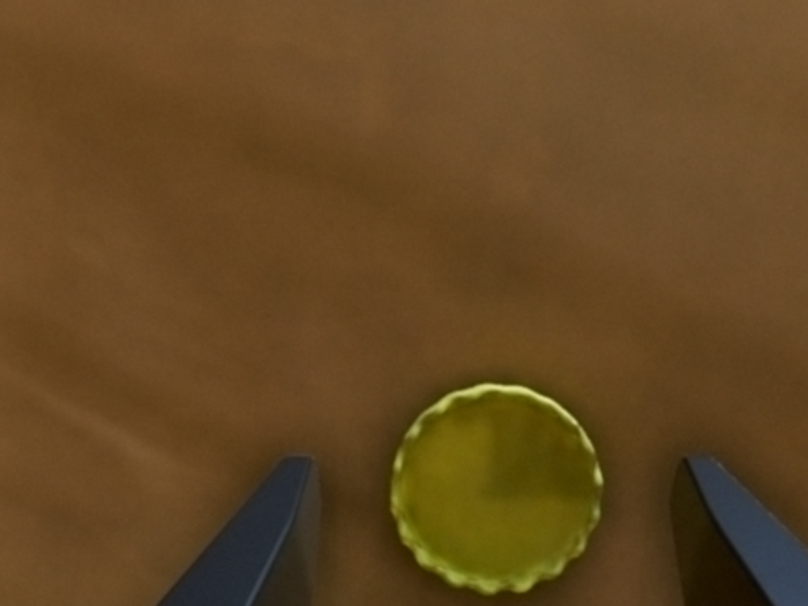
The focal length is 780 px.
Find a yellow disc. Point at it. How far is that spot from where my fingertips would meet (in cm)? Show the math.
Where the fingertips would meet: pixel (495, 481), depth ≈ 11.4 cm
Yellow disc: pixel (531, 496), depth ≈ 11.9 cm
Forward = object depth − fingertip depth = 11.9 − 11.4 = 0.5 cm
Right of the fingertips ≈ 0.6 cm
Down from the fingertips ≈ 0.3 cm
Distance = √(forward² + right² + down²) = √(0.5² + 0.6² + 0.3²) = 0.8 cm
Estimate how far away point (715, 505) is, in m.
0.099
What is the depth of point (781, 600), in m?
0.084
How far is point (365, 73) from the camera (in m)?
0.113
